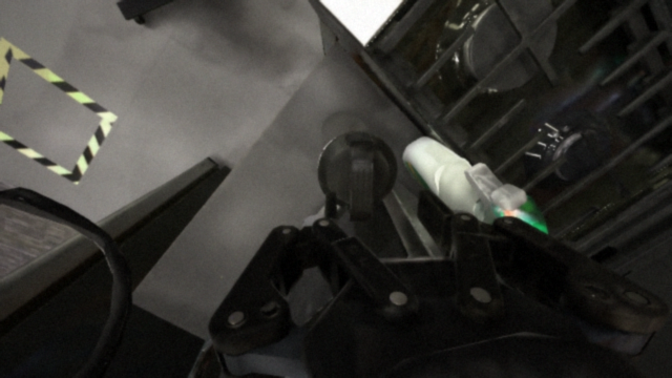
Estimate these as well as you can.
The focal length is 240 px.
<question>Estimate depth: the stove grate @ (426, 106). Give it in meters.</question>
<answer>Approx. 0.332 metres</answer>
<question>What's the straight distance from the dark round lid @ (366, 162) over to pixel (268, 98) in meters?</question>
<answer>Approx. 1.146 metres</answer>
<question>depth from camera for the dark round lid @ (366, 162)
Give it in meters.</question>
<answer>Approx. 0.185 metres</answer>
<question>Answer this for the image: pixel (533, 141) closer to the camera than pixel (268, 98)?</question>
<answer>Yep</answer>
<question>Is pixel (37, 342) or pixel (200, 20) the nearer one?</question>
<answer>Pixel (37, 342)</answer>
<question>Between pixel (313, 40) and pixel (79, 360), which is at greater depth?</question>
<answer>Pixel (313, 40)</answer>
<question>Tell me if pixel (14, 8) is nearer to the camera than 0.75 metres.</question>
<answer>Nope</answer>
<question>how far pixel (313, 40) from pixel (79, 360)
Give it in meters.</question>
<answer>Approx. 1.239 metres</answer>
